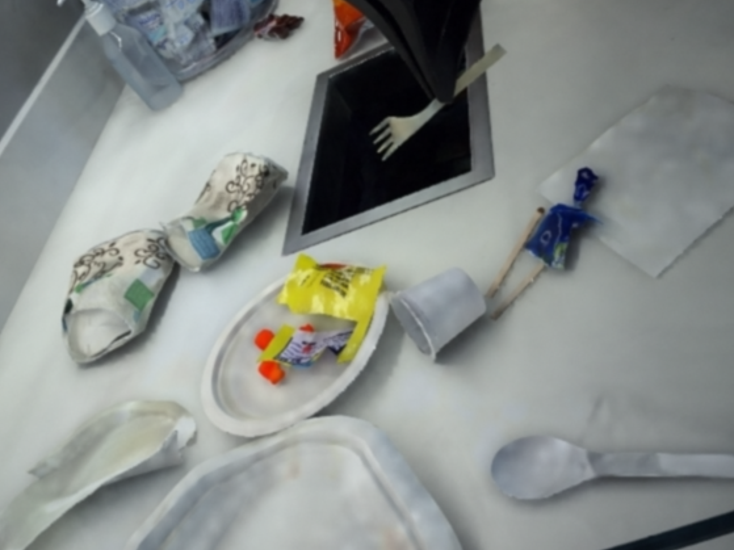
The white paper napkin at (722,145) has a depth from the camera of 51.6 cm.
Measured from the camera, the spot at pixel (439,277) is 51.2 cm away.
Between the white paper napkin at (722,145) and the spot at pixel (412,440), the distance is 26.3 cm.
